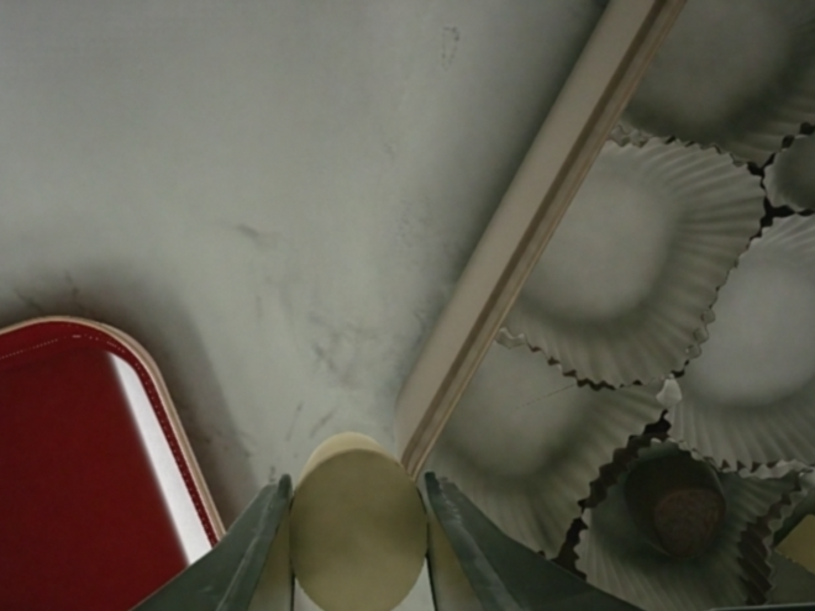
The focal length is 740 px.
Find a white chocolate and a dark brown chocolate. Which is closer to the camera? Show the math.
White chocolate: at (350, 538), depth: about 14.4 cm
Dark brown chocolate: at (674, 496), depth: about 23.1 cm
Comparison: 14.4 < 23.1
Answer: white chocolate
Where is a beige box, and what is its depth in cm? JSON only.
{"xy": [588, 109], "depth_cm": 17.7}
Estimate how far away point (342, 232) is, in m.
0.230
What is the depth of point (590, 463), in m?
0.229
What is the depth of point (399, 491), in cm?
14.1
